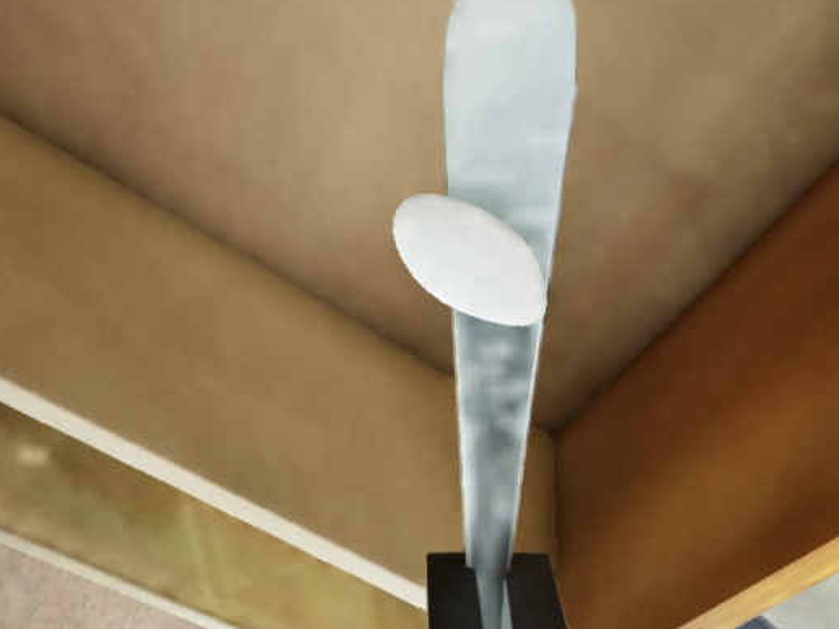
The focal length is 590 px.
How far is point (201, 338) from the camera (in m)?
0.227
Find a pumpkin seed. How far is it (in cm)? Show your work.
Pixel: (471, 246)
Opposite edges: (394, 221), (545, 297)
Span in the image = √((545 - 394)² + (297 - 221)²) = 169 px
Actual span ≈ 1.9 cm
Distance = focal length × actual span / span in the image = 590 × 1.9 / 169 = 6.6 cm
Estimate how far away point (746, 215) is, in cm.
23.2
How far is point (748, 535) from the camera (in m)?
0.166
